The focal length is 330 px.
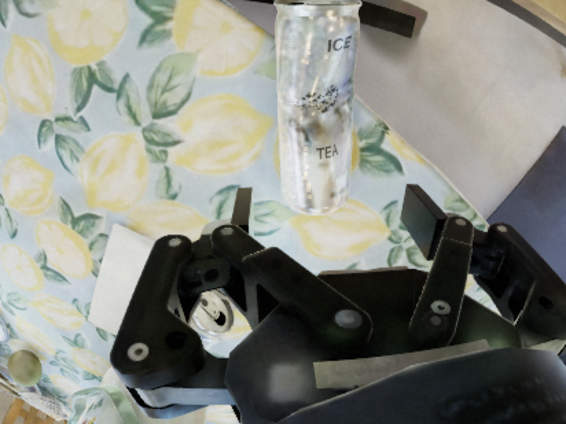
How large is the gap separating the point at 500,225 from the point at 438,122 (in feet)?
3.452

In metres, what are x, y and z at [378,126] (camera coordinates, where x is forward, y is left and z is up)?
(0.258, -0.079, 0.070)

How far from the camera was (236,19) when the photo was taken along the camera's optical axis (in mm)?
212

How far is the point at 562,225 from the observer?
1.259 m

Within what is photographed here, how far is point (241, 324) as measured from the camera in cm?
37.0

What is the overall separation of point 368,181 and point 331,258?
0.291 ft

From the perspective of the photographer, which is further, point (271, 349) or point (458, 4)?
point (458, 4)

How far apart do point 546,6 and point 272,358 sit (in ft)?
0.983

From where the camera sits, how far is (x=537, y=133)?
1.032m

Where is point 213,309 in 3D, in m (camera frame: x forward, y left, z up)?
(0.311, 0.069, -0.097)

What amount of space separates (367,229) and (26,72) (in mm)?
355

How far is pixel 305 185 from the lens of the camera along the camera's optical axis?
0.224m

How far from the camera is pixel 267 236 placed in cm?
30.8

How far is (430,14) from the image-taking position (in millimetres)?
830

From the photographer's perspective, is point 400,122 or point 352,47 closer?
point 352,47

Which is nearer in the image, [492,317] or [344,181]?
[492,317]

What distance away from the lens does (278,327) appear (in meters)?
0.080

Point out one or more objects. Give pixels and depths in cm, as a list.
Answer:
- silver can (316, 184): 22.2 cm
- yellowish-green ball (19, 364): 36.9 cm
